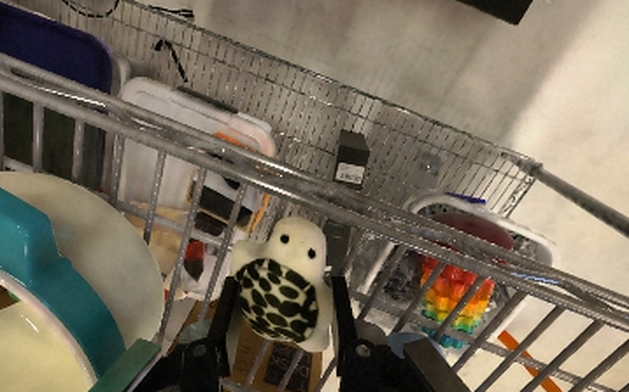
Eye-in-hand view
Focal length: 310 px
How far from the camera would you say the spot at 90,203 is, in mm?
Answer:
135 mm
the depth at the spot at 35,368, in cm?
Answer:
17.4 cm
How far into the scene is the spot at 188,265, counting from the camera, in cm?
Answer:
57.6 cm
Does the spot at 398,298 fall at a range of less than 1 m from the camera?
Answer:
yep
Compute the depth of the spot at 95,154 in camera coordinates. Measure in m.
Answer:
0.540 m
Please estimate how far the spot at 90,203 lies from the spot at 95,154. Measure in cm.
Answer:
50.7 cm
